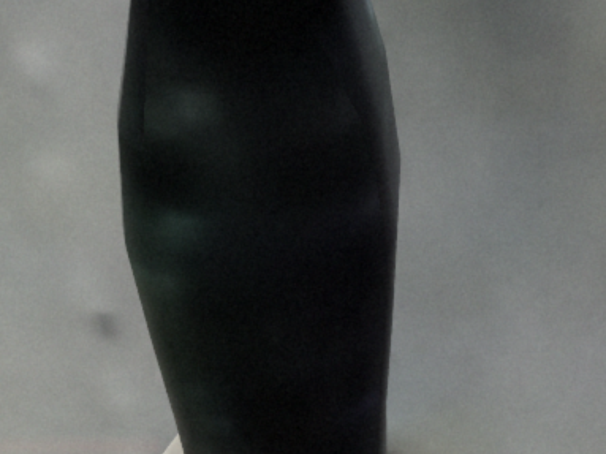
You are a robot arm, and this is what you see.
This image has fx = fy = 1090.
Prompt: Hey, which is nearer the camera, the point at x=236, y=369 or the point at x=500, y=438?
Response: The point at x=236, y=369

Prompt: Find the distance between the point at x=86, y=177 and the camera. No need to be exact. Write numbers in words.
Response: Eight inches

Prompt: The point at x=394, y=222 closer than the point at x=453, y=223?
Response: Yes

